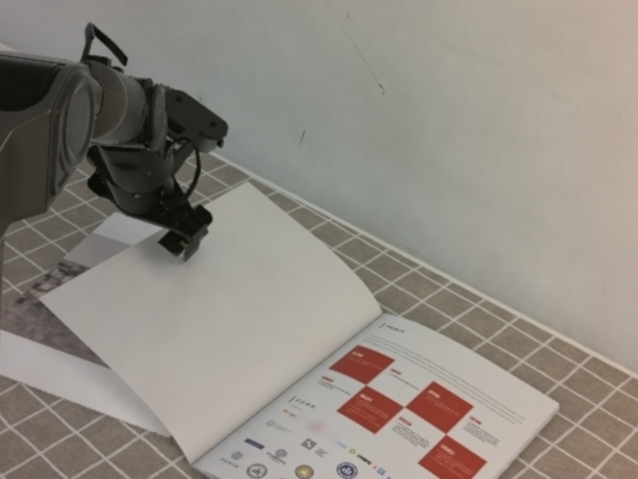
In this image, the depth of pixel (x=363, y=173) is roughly 119.0cm.
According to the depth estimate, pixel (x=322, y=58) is 115.9cm from the camera.
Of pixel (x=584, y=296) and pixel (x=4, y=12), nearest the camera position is pixel (x=584, y=296).
